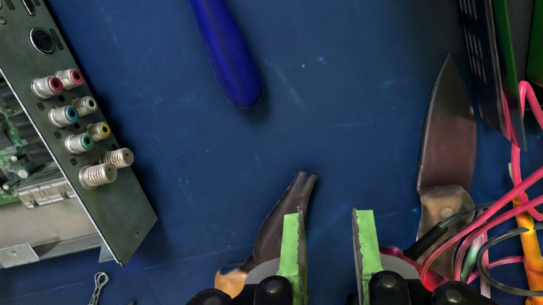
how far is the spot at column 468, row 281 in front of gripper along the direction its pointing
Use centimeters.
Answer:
In the pointing direction, the distance still to close between the jaws and the spot at column 468, row 281 is 3.9 cm.
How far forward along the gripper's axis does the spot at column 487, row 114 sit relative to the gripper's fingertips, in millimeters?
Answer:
The along-axis distance from the fingertips to the spot at column 487, row 114 works out to 33 mm.
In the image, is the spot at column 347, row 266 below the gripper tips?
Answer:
Yes.
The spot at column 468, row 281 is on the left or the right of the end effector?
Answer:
To grasp the spot at column 468, row 281, the jaws have to slide right.
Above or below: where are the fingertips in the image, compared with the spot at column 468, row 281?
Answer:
The fingertips appear above the spot at column 468, row 281 in the image.
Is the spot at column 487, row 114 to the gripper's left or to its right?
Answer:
Compared with the jaws, the spot at column 487, row 114 is off to the right.
